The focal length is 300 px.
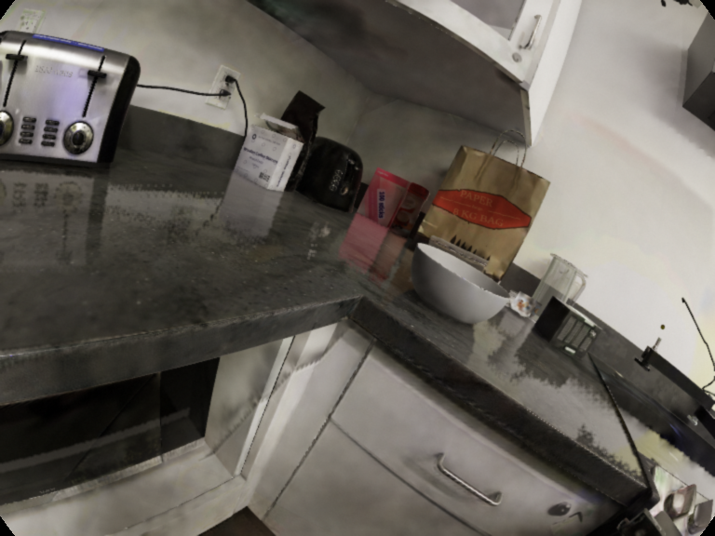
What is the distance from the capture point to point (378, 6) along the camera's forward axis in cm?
42.4

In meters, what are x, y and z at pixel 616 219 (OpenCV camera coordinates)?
(0.774, -0.146, 0.652)

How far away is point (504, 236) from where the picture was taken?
65.4 centimetres

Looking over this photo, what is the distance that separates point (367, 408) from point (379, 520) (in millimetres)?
240

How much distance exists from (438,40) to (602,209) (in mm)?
669

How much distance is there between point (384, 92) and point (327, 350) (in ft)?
3.267

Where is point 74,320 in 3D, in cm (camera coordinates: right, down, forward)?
(-16.6, 3.1, 11.8)

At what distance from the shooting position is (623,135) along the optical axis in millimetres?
607

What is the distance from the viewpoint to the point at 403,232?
0.928 m

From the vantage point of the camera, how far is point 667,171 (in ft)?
1.744

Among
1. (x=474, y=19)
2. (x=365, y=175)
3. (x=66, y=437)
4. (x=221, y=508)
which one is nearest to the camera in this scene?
(x=66, y=437)

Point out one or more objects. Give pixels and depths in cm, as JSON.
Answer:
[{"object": "brown paper bag", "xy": [498, 194], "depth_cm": 64.2}, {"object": "black box", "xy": [569, 336], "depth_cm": 53.6}, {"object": "white bowl", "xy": [433, 279], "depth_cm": 39.2}, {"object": "white printed box", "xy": [275, 169], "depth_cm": 69.6}, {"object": "black toaster", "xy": [330, 182], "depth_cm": 79.3}]

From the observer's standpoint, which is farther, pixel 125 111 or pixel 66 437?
pixel 125 111

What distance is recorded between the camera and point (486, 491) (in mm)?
293

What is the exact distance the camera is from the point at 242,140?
0.765m

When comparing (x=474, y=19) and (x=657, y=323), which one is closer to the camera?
(x=474, y=19)

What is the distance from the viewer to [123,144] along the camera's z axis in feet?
1.653

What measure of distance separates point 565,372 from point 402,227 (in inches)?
24.95
